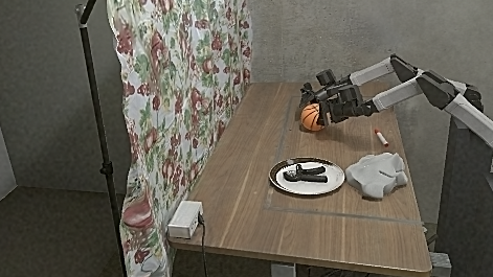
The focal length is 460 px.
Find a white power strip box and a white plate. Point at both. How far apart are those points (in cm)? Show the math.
White power strip box: pixel (181, 216), depth ~ 143.2 cm
White plate: pixel (315, 187), depth ~ 158.2 cm
Offset in the image plane ~ 46.7 cm
Depth offset = 158.2 - 143.2 = 15.0 cm
Straight-line distance = sqrt(offset in the image plane**2 + depth offset**2) = sqrt(46.7**2 + 15.0**2) = 49.0 cm
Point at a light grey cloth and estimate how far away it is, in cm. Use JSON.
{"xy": [376, 182], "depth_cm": 149.3}
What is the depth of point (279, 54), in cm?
258.8
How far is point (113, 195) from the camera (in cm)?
131.2
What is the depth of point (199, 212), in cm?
147.2
